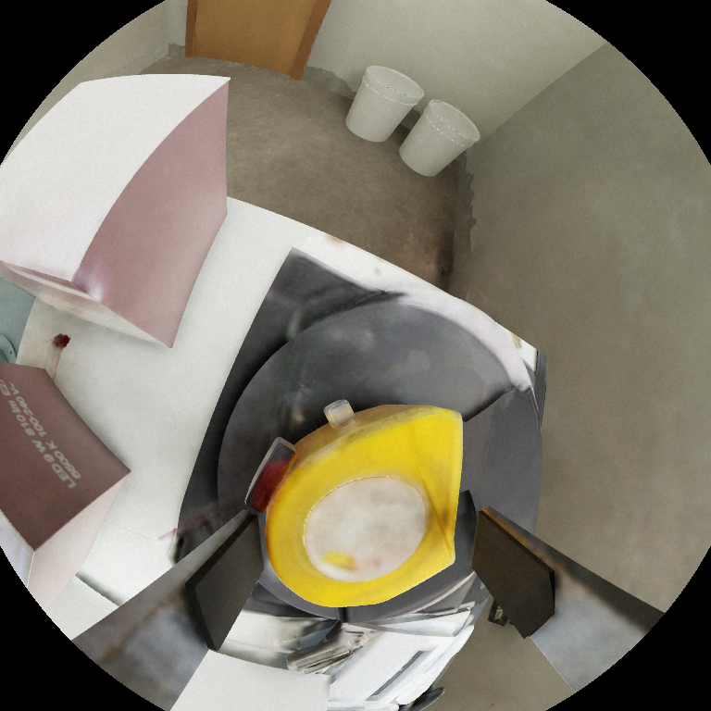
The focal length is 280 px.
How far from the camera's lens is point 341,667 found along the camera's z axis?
115mm

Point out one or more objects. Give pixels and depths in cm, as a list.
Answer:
- pink box [143,206]: 5.5 cm
- white cover plates [367,668]: 11.5 cm
- yellow tape measure [332,505]: 8.9 cm
- small metal fitting [340,648]: 11.1 cm

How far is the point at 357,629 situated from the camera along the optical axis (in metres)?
0.121

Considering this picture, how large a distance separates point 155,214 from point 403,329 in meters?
0.135

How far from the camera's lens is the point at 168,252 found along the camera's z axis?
0.276ft

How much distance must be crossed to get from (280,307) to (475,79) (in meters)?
1.722

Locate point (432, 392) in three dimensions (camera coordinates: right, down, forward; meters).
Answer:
(0.046, 0.022, 0.160)

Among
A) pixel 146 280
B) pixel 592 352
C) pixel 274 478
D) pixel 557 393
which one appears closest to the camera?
pixel 146 280

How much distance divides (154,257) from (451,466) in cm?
13.8

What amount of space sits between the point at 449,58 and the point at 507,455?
5.721 ft

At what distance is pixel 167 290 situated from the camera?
96 millimetres

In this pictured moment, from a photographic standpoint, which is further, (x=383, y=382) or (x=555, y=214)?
(x=555, y=214)

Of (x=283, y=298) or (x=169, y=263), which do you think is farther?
(x=283, y=298)

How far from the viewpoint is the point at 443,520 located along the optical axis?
99mm

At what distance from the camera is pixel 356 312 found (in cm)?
15.0

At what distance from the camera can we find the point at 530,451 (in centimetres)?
17.9

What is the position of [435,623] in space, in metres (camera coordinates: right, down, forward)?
(0.067, 0.224, 0.148)

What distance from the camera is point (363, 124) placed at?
1.071m
